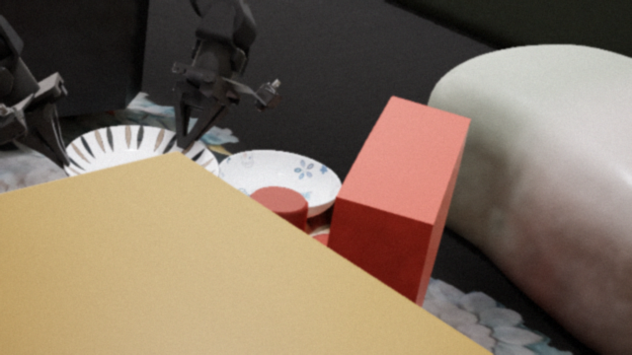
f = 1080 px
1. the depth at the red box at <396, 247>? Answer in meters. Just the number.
1.03
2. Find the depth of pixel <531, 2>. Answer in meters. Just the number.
2.30
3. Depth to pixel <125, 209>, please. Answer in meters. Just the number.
0.78
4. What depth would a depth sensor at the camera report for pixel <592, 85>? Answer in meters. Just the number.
1.54
